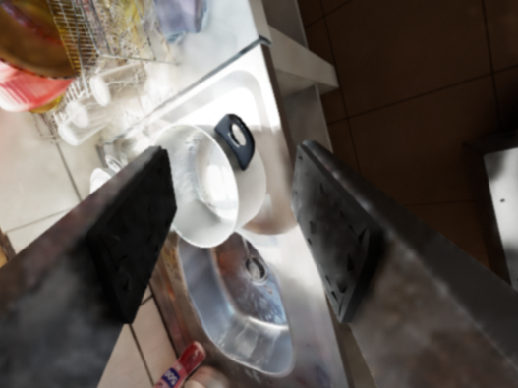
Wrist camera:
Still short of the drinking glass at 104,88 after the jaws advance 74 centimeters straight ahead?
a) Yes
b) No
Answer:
b) No
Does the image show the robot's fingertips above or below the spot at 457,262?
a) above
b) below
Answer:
a) above
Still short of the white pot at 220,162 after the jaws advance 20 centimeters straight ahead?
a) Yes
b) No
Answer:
a) Yes
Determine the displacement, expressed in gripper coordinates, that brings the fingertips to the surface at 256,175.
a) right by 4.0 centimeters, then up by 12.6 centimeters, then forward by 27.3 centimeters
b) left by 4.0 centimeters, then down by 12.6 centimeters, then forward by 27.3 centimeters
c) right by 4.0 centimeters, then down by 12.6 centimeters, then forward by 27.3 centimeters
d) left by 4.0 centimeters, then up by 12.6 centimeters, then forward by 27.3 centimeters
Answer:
c) right by 4.0 centimeters, then down by 12.6 centimeters, then forward by 27.3 centimeters
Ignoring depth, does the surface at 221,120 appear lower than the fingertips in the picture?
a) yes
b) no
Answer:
b) no
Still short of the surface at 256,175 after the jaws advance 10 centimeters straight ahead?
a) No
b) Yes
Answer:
b) Yes
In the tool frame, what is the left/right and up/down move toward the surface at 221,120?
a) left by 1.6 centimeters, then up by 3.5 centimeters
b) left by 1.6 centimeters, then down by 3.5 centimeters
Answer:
b) left by 1.6 centimeters, then down by 3.5 centimeters
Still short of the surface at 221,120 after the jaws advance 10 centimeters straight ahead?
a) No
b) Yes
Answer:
b) Yes
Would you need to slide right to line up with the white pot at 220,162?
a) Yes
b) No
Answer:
b) No
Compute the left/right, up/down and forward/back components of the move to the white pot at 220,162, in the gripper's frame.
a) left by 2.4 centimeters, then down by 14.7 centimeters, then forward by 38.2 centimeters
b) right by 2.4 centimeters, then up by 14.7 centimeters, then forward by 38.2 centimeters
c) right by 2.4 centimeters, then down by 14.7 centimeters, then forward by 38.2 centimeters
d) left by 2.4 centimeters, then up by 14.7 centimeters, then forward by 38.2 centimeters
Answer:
a) left by 2.4 centimeters, then down by 14.7 centimeters, then forward by 38.2 centimeters
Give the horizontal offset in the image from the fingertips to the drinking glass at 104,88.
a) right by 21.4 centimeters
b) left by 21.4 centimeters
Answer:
b) left by 21.4 centimeters
